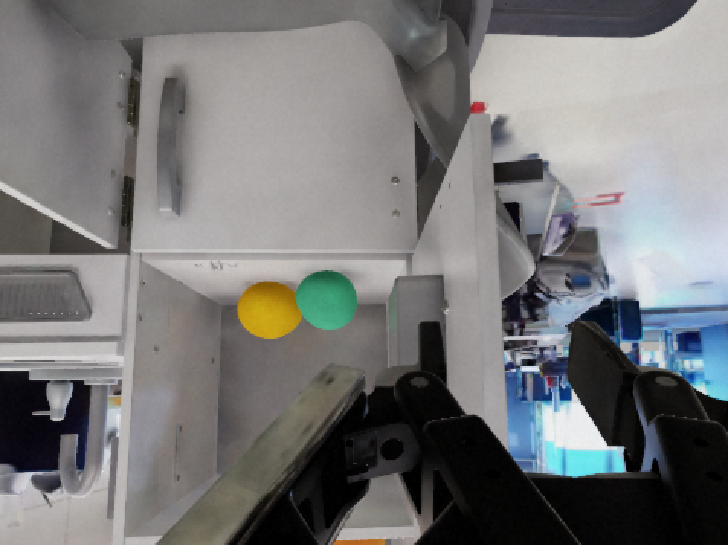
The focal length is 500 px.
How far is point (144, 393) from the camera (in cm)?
44.6
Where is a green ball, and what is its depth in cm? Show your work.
Location: (315, 299)
Endpoints: (296, 299), (357, 299)
Size in the image = 357 − 296 = 61 px
Actual size ≈ 5.9 cm
Depth = focal length × actual size / size in the image = 500 × 5.9 / 61 = 48.4 cm
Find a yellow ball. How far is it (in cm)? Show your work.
Location: (270, 316)
Endpoints: (270, 281), (270, 338)
Size in the image = 338 − 281 = 57 px
Actual size ≈ 6.3 cm
Depth = focal length × actual size / size in the image = 500 × 6.3 / 57 = 55.3 cm
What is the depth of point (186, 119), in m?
0.452
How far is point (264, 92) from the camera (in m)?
0.461
